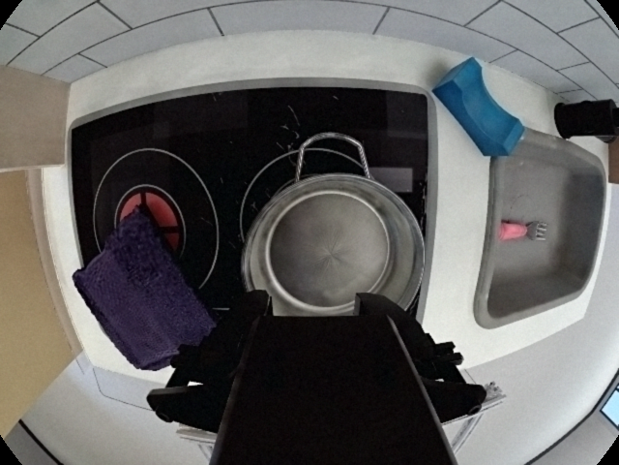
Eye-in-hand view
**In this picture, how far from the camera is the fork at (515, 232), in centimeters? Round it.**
About 22 cm.

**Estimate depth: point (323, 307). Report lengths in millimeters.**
About 165 mm.

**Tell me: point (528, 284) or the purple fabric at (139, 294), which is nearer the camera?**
The purple fabric at (139, 294).

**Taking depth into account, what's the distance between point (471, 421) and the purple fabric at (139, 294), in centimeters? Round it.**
About 49 cm.

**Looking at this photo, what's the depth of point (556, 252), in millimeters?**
About 242 mm.

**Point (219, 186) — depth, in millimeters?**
About 145 mm.

